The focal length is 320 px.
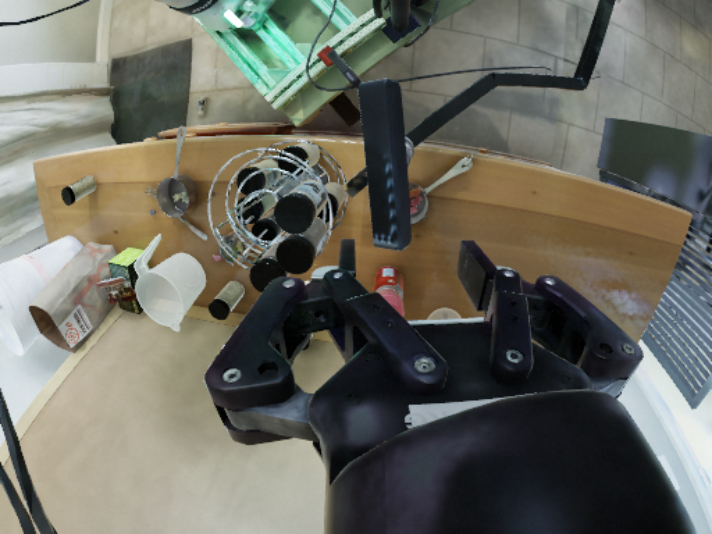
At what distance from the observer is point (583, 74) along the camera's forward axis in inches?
12.92

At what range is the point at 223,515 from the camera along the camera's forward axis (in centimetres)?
32.4

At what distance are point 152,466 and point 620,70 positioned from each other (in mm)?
2145

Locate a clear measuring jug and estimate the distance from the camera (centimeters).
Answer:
(174, 291), 67.1 centimeters

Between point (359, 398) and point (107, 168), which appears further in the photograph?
point (107, 168)

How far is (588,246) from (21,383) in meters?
1.467

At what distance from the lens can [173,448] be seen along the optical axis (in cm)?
39.9

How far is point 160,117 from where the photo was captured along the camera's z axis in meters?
1.343

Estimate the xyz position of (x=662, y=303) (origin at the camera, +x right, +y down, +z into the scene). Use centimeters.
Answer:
(112.6, 13.5, 79.0)

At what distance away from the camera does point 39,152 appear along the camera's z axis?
2.841 feet

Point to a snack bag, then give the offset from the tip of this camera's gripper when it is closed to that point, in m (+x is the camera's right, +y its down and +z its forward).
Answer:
[117, 292], offset (-0.565, 0.065, 0.409)

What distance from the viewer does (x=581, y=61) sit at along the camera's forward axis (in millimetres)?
324

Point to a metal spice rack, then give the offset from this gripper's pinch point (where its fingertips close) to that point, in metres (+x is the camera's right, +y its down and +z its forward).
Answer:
(317, 171), offset (-0.094, -0.157, 0.361)

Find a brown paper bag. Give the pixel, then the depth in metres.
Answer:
(74,285), 0.526 metres

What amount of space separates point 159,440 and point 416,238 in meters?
0.577

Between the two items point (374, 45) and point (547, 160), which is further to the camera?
point (547, 160)

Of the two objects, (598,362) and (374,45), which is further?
(374,45)

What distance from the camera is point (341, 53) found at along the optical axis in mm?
498

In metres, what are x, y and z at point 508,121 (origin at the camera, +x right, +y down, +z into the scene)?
(0.674, -0.644, 1.212)

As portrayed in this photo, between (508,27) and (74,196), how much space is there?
5.424 feet

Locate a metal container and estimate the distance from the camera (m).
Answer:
[177, 210], 0.596 m

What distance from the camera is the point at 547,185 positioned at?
50.1 centimetres
